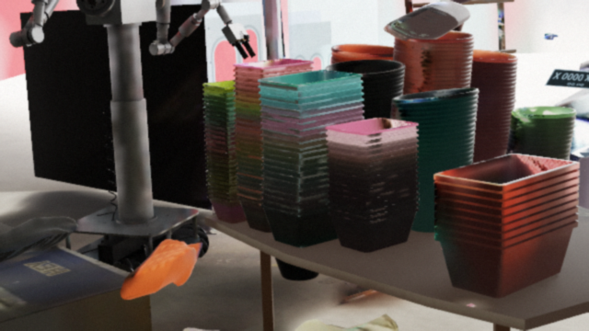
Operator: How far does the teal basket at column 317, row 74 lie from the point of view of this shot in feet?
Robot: 10.8 ft
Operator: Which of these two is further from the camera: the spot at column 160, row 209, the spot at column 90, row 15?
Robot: the spot at column 160, row 209
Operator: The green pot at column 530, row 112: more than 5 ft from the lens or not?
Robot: yes
